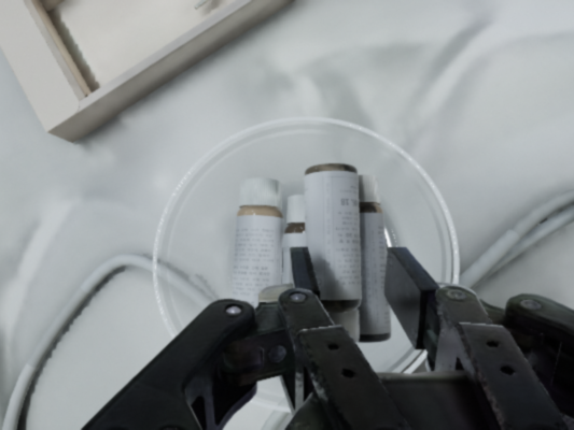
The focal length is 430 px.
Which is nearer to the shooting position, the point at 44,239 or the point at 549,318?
the point at 549,318

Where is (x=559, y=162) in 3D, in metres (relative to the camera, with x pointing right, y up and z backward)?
(0.149, 0.029, -0.240)

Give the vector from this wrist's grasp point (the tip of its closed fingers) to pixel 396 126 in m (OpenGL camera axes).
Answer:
(0.040, 0.073, -0.079)

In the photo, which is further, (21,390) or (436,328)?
(21,390)

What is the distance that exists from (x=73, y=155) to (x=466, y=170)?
23.7 centimetres

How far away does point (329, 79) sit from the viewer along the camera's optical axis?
257 mm

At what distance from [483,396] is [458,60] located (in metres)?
0.22

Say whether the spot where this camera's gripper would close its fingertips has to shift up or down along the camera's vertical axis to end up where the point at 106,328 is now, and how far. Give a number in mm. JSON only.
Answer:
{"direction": "down", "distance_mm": 46}

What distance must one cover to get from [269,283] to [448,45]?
0.573 ft

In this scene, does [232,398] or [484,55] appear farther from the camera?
[484,55]

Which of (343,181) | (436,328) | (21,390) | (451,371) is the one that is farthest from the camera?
(21,390)

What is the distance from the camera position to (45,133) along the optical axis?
0.27 metres

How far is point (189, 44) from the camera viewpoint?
9.51 inches

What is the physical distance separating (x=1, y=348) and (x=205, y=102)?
0.20m

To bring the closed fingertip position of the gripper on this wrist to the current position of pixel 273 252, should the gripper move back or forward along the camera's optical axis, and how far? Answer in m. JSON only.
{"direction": "forward", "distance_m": 0.031}

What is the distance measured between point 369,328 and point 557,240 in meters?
0.12

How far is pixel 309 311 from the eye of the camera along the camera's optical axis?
11.5 centimetres

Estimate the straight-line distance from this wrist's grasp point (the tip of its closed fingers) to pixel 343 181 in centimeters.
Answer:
3.7

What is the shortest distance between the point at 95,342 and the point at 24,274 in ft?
0.21

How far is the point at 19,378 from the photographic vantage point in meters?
0.24

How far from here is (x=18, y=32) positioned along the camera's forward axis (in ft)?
0.81

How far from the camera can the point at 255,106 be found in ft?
0.85

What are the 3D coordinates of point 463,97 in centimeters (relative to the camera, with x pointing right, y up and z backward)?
(10.1, 6.8, -24.9)

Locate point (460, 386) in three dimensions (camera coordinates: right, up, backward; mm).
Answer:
(37, -37, -93)

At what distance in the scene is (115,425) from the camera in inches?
3.06

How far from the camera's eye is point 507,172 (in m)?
0.24

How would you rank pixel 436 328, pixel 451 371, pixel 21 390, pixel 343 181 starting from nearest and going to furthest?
pixel 451 371 < pixel 436 328 < pixel 343 181 < pixel 21 390
